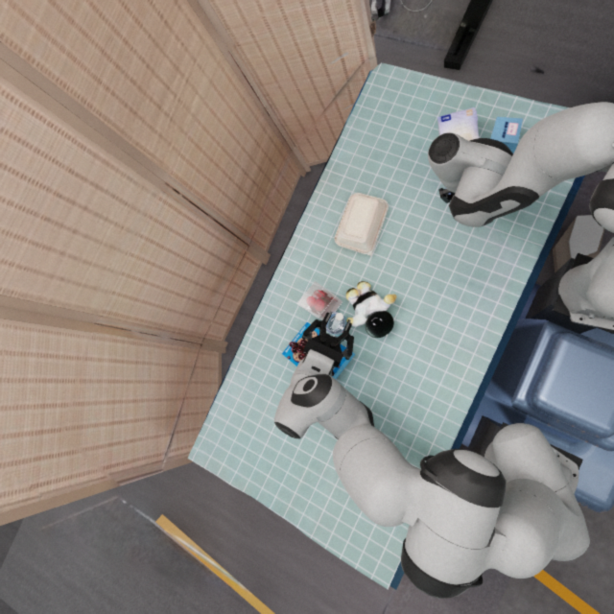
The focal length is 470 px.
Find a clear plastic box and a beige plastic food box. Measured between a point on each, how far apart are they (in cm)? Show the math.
Clear plastic box: at (319, 295), depth ~ 134.4 cm
Beige plastic food box: at (365, 207), depth ~ 140.1 cm
Difference in the image plane ~ 29.6 cm
Depth difference = 140.1 - 134.4 = 5.7 cm
Total distance = sqrt(difference in the image plane**2 + depth difference**2) = sqrt(29.6**2 + 5.7**2) = 30.1 cm
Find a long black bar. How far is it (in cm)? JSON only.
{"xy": [464, 33], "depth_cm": 221.8}
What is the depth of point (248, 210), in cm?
200.2
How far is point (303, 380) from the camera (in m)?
1.04
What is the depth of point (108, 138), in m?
1.21
